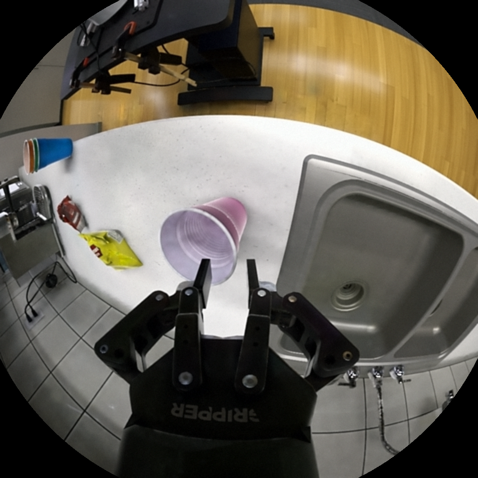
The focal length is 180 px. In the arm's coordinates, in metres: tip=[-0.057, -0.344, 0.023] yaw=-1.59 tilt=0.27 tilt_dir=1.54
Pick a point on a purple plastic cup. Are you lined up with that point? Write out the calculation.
Purple plastic cup: pixel (220, 223)
Going straight down, the gripper lands at: (236, 255)
Error right in the image ≈ -0.015 m
Error up in the image ≈ 0.031 m
Image right, in the arm's axes = (cos(yaw), sin(yaw)) = (cos(-1.59), sin(-1.59)) = (-0.019, -1.000)
Image up, in the arm's axes = (-sin(yaw), cos(yaw)) = (1.000, -0.019)
Move = error right * image right + error up * image up = -0.015 * (-0.019, -1.000) + 0.031 * (1.000, -0.019) = (0.031, 0.014) m
Target = tip + move = (-0.057, -0.344) + (0.031, 0.014) = (-0.026, -0.330) m
Distance to move = sqrt(0.031^2 + 0.014^2) = 0.034 m
Lined up (within 0.02 m)? 0.034 >= 0.02, so no
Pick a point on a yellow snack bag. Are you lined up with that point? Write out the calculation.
Yellow snack bag: pixel (121, 259)
Going straight down, the gripper lands at: (236, 255)
Error right in the image ≈ -0.311 m
Error up in the image ≈ -0.122 m
Image right, in the arm's axes = (cos(yaw), sin(yaw)) = (cos(-1.59), sin(-1.59)) = (-0.019, -1.000)
Image up, in the arm's axes = (-sin(yaw), cos(yaw)) = (1.000, -0.019)
Move = error right * image right + error up * image up = -0.311 * (-0.019, -1.000) + (-0.122) * (1.000, -0.019) = (-0.116, 0.313) m
Target = tip + move = (-0.057, -0.344) + (-0.116, 0.313) = (-0.173, -0.031) m
Distance to move = sqrt((-0.116)^2 + 0.313^2) = 0.334 m
Lined up (within 0.02 m)? 0.334 >= 0.02, so no
